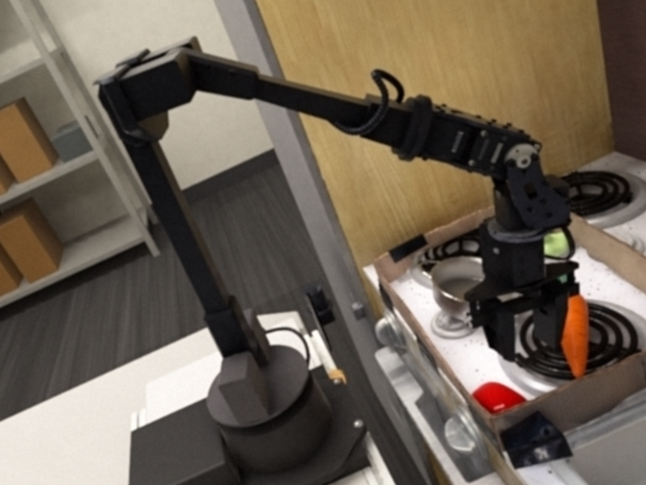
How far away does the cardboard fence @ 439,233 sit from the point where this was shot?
around 748 mm

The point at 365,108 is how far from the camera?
around 407 mm

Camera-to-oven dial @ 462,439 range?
around 586 mm

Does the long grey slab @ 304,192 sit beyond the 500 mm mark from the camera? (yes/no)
yes

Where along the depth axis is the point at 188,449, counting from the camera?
around 524 mm

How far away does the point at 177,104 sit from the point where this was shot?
around 355 mm

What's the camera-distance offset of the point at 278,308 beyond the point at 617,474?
around 1319 mm

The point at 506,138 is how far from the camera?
around 419 mm

